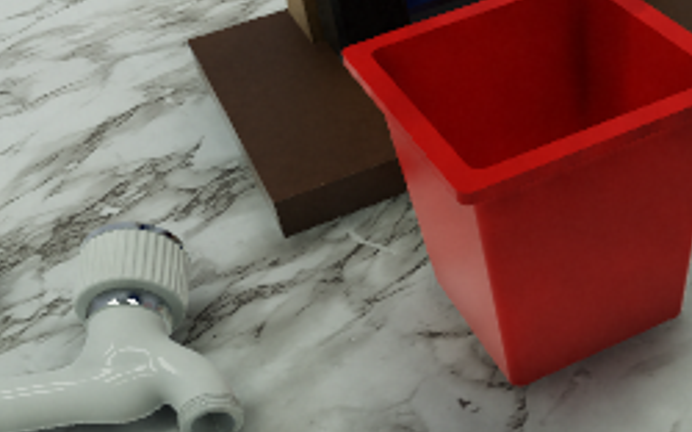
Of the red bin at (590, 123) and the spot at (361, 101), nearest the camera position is the red bin at (590, 123).
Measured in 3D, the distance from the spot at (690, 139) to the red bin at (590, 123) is 3.0 inches.
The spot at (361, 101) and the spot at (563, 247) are 6.7 inches apart.
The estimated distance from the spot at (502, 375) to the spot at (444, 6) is 8.8 inches.
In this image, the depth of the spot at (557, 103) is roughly 13.4 inches.
